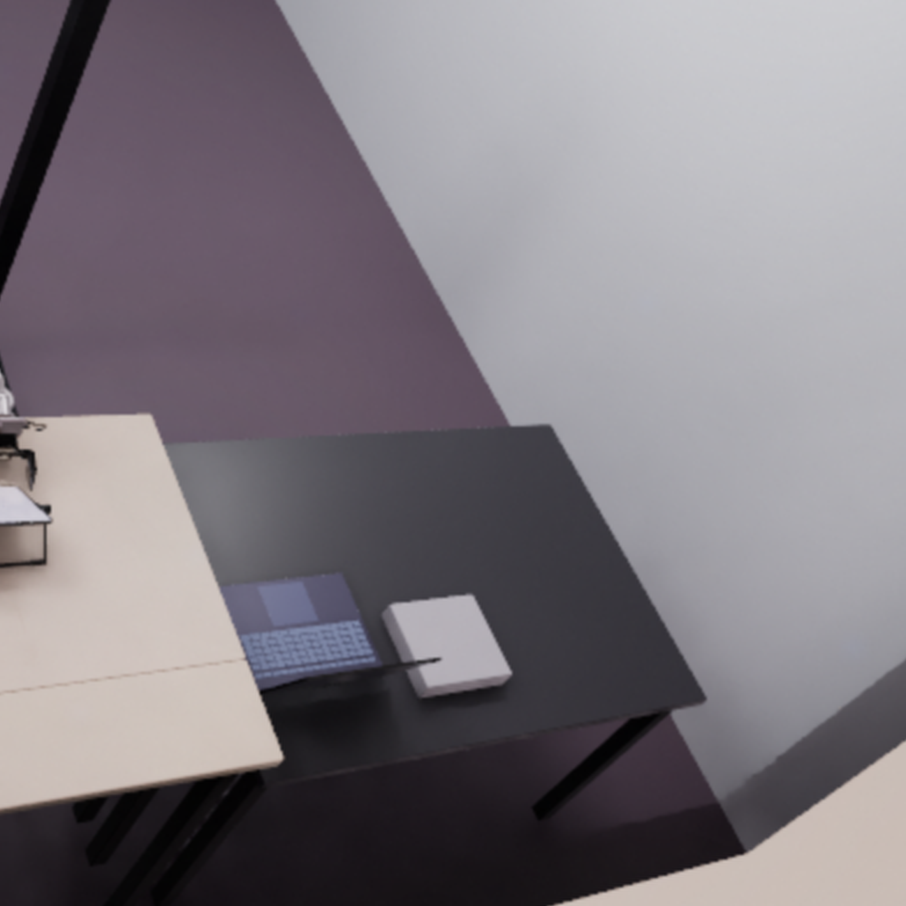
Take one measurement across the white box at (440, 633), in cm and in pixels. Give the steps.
Real size ~ 20.5 cm
Edges: (426, 600), (466, 690)
Size in the image = sqrt((466 - 426)**2 + (690 - 600)**2) = 98 px
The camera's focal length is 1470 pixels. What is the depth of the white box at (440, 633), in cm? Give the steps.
Depth = focal length * real size / size in the image = 1470 * 20.5 / 98 = 307.5 cm
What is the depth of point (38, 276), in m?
4.298
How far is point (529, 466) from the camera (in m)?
3.578
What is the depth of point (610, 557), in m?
3.481
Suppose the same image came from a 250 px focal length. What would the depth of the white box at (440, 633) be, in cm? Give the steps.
Depth = focal length * real size / size in the image = 250 * 20.5 / 98 = 52.3 cm
